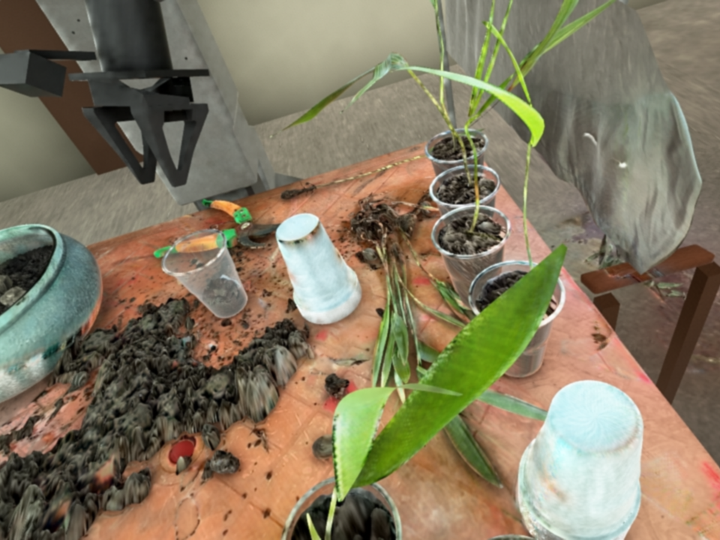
Q1. Which is further into the scene, the planted cup located at (473, 238) or the spot at pixel (616, 465)?
[a] the spot at pixel (616, 465) [b] the planted cup located at (473, 238)
A1. b

Q2. Quick one: depth of the clear plastic cup located at (198, 251)?
[a] 113.6 cm [b] 79.1 cm [c] 55.0 cm [d] 38.3 cm
A2. c

Q3. Estimate, in the real 3D scene, the distance from the planted cup located at (473, 238) to the clear plastic cup located at (198, 251).
[a] 31.9 cm [b] 18.8 cm [c] 91.9 cm [d] 54.2 cm
A3. a

Q4. Straight-line distance, the stacked cup located at (560, 471) to the spot at pixel (616, 465)?
[a] 3.1 cm [b] 5.6 cm [c] 9.9 cm [d] 1.8 cm
A4. a

Q5. Estimate the real-world distance between the spot at pixel (310, 310) and the spot at pixel (84, 49).
[a] 58.3 cm [b] 29.1 cm
A5. a

Q6. From the camera's point of view, is the spot at pixel (310, 310) or the stacked cup located at (560, 471) farther away?
[a] the spot at pixel (310, 310) [b] the stacked cup located at (560, 471)
A6. a

